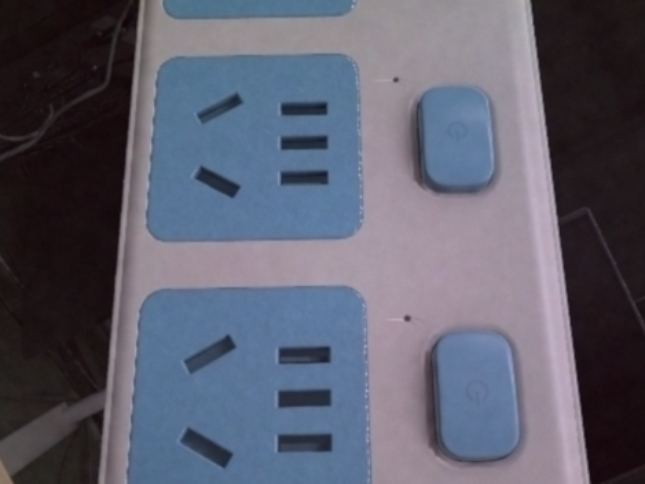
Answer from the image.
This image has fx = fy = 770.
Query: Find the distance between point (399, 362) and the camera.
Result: Close to 11.2 cm.
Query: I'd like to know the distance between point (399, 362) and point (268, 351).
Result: Roughly 1.9 cm in a straight line.
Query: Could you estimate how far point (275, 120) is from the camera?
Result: Estimated at 12.7 cm.
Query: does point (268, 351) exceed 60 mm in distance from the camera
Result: yes
